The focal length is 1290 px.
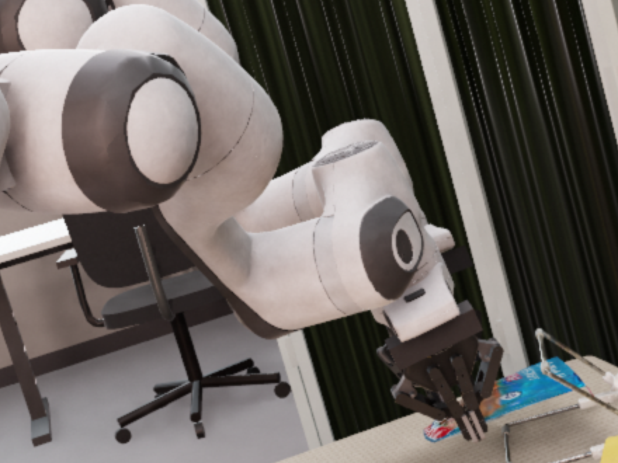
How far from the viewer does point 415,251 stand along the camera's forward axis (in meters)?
1.191

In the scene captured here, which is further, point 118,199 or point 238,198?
point 238,198

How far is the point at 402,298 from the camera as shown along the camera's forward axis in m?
1.243

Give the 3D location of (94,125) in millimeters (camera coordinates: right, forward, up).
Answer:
(-129, 794, 64)

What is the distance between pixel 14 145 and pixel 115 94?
0.258 ft

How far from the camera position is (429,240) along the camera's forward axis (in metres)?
1.268

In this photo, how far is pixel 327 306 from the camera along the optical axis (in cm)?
117.6

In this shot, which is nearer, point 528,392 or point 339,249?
point 339,249

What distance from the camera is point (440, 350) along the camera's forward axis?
1.238 meters

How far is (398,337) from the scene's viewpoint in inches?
49.05

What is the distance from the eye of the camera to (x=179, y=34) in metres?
0.926

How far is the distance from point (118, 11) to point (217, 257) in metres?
0.271

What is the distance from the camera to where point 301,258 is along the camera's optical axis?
3.837ft

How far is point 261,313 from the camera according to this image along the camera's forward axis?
119.6 cm

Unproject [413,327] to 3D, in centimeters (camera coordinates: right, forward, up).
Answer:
(9.9, 121.7, -9.1)

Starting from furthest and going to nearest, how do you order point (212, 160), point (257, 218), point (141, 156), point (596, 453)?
point (257, 218) > point (596, 453) > point (212, 160) > point (141, 156)

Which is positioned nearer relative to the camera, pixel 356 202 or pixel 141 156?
pixel 141 156

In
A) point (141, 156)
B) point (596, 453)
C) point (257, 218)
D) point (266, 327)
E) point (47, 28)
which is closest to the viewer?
point (141, 156)

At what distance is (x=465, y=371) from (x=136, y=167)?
60.3 centimetres

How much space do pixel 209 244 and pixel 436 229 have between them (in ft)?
1.301

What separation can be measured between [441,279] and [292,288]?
0.159 meters

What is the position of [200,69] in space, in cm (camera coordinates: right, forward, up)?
(-7.7, 93.2, 11.6)

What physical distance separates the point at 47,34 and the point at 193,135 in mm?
335
